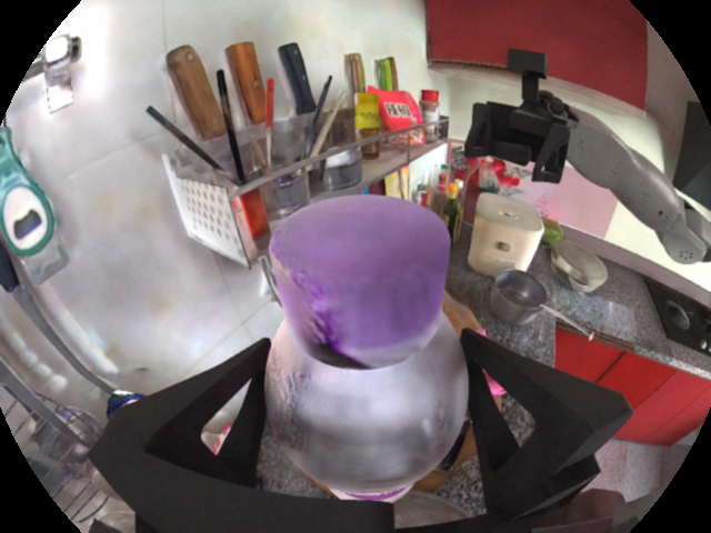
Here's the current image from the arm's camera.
Given the green peeler at pixel (57, 251) and the knife at pixel (256, 106), the farther one from the lens is the knife.
Given point (516, 281) and point (577, 209), the farther one from the lens is point (577, 209).
Given the white rice cooker at pixel (508, 220) and point (459, 212), the farther one from the lens is point (459, 212).
Given point (200, 225) and point (270, 363), the farther one from the lens is point (200, 225).
